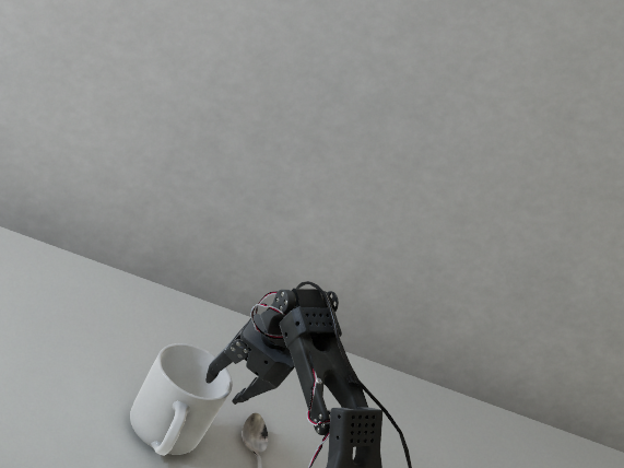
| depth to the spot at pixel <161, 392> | 2.43 m. |
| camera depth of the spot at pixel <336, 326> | 2.32 m. |
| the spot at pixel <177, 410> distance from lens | 2.42 m. |
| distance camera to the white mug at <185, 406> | 2.43 m. |
